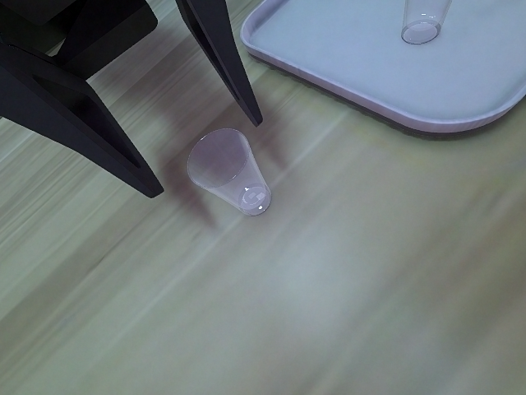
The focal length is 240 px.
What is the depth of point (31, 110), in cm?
8.0
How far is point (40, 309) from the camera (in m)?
0.18
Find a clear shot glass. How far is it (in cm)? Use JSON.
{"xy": [225, 151], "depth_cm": 13.2}
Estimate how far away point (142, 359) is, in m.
0.14
